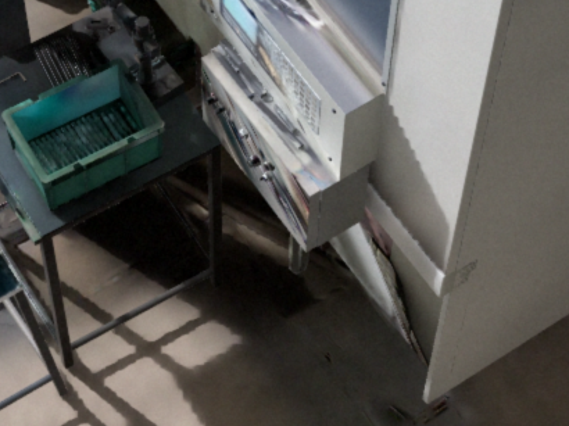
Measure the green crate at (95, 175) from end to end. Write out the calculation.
True size ≈ 32.2 cm
Edge pixels: (22, 163), (150, 101)
Size in pixels = √((150 − 22)² + (163 − 101)²) = 142 px
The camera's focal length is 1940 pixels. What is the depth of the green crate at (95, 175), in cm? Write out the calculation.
Distance from the camera = focal length × true size / size in pixels = 1940 × 32.2 / 142 = 439.9 cm
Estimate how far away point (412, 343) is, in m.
4.720
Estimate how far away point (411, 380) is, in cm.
484.7
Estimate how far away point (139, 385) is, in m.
4.815
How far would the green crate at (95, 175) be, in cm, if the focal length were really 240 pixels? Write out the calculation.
Distance from the camera = focal length × true size / size in pixels = 240 × 32.2 / 142 = 54.4 cm
